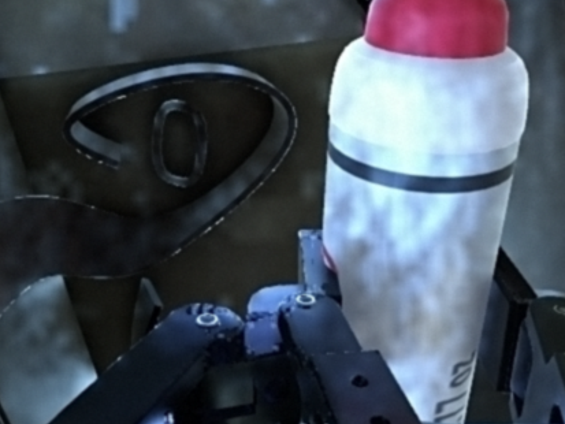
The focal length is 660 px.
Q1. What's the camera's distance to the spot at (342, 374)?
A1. 9.7 cm

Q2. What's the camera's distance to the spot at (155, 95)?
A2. 31.2 cm

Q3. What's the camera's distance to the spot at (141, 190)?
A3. 32.5 cm

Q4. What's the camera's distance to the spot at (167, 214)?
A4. 32.8 cm

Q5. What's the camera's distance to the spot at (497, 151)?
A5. 12.3 cm

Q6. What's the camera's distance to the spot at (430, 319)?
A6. 13.7 cm

